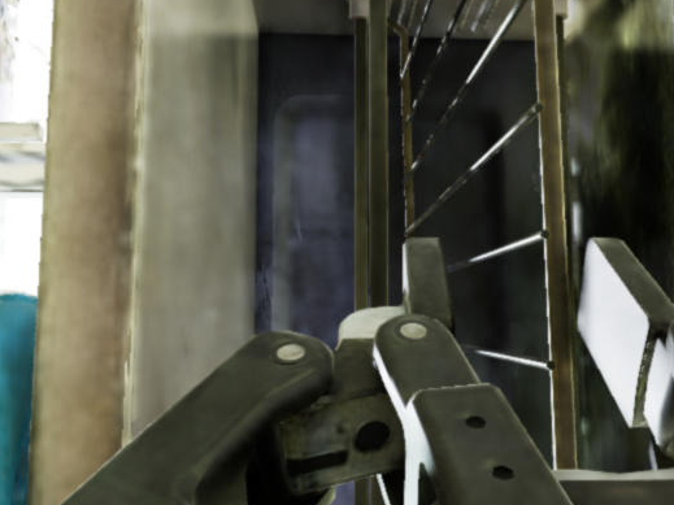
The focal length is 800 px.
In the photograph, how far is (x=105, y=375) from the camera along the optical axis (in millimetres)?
157

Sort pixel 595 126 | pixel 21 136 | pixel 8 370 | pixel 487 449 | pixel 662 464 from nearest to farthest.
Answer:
pixel 487 449
pixel 662 464
pixel 8 370
pixel 595 126
pixel 21 136

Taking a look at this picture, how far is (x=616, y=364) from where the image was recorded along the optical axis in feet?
0.471

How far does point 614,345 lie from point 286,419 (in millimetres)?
67

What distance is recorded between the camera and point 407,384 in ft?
0.349

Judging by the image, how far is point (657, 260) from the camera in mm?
304

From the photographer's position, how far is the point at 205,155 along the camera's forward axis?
10.02 inches

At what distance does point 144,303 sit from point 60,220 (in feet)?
0.079

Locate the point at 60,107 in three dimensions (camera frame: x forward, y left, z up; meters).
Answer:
(0.164, 0.055, 0.029)

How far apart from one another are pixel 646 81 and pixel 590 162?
2.85 inches

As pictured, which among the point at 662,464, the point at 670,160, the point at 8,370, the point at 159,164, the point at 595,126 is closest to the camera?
the point at 662,464

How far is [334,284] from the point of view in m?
0.444

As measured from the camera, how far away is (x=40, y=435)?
0.511ft

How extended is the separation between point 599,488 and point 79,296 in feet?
0.352

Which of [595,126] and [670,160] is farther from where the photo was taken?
[595,126]

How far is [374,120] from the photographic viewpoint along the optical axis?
267mm

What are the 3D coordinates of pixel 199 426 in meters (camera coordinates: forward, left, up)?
(0.099, 0.017, -0.021)

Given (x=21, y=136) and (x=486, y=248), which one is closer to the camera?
(x=486, y=248)

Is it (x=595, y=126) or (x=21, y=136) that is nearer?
(x=595, y=126)

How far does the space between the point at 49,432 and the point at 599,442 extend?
0.929 feet

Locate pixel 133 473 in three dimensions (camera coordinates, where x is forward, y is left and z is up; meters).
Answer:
(0.091, 0.023, -0.025)

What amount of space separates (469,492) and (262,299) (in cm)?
35.8

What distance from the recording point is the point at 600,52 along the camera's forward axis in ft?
1.209
